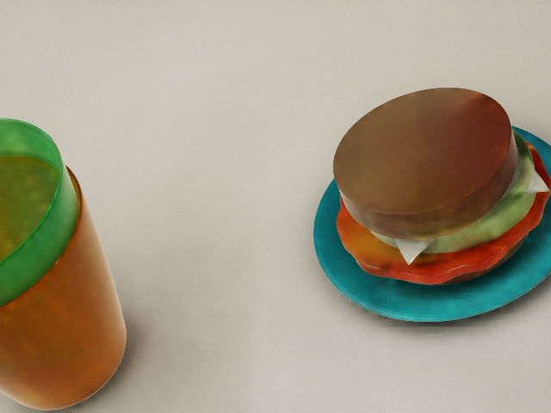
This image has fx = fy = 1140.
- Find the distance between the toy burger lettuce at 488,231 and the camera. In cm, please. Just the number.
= 40.3
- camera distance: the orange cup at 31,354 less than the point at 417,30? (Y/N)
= Y
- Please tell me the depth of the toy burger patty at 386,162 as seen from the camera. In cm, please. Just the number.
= 41.5
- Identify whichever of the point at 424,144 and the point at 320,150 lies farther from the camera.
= point at 320,150
